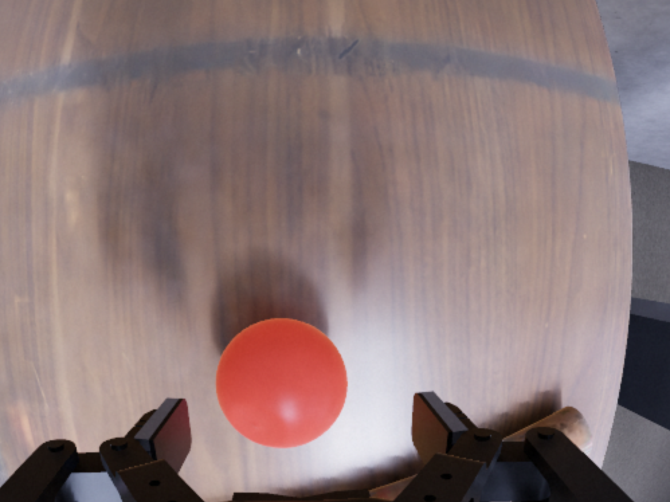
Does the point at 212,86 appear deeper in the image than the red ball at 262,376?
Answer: Yep
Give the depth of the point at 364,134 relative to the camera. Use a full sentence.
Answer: As far as I can tell, the point at 364,134 is 8.4 inches from the camera.
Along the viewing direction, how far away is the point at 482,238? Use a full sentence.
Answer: The point at 482,238 lies at roughly 8.7 inches from the camera.
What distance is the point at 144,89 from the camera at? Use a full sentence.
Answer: The camera is separated from the point at 144,89 by 7.8 inches.
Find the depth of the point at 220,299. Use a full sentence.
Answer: The point at 220,299 lies at roughly 8.1 inches from the camera.
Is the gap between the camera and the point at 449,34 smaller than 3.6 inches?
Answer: Nope
